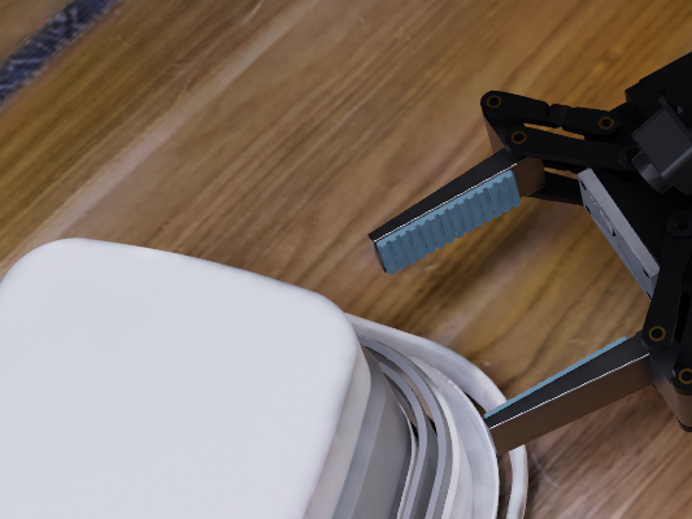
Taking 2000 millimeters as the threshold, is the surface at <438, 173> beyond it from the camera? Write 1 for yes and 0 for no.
0
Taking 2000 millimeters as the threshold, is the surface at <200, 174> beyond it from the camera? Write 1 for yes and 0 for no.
0
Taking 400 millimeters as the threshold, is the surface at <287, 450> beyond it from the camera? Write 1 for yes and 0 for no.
1
